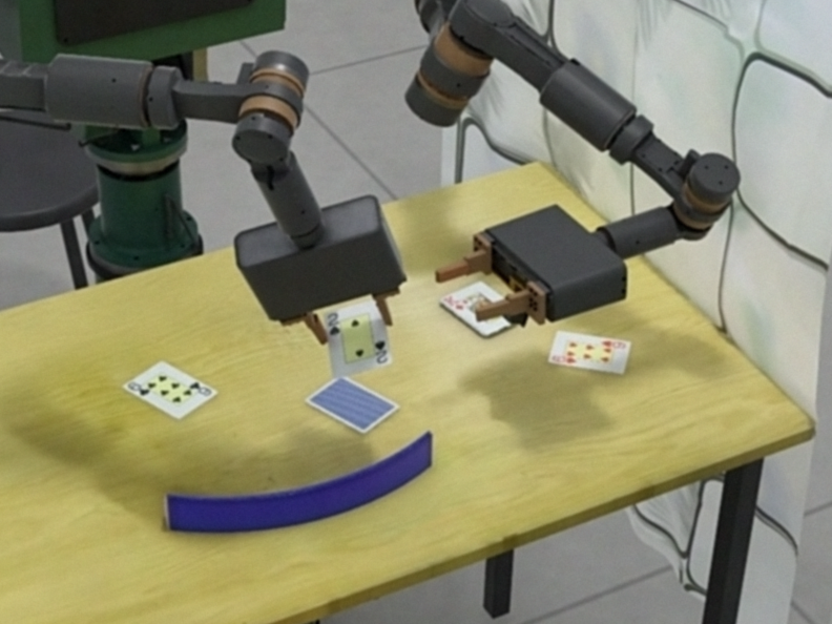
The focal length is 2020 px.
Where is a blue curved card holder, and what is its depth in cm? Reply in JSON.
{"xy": [386, 475], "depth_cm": 206.0}
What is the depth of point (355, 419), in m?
2.166
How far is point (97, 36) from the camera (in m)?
2.213
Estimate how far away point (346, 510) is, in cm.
205.2
